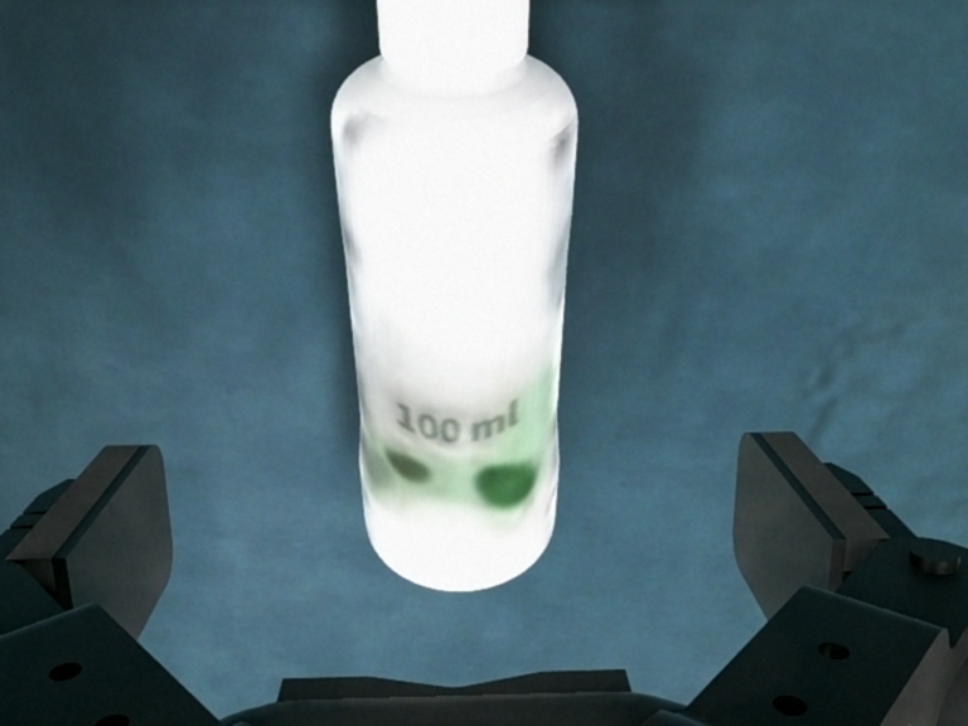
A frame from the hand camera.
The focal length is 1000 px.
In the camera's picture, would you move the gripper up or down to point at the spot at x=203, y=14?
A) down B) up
B
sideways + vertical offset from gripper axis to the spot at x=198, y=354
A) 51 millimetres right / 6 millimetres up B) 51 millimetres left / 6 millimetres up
B
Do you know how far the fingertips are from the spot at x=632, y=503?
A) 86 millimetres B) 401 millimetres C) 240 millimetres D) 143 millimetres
A
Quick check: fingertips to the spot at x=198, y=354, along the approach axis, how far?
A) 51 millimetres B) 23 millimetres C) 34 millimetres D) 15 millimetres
A
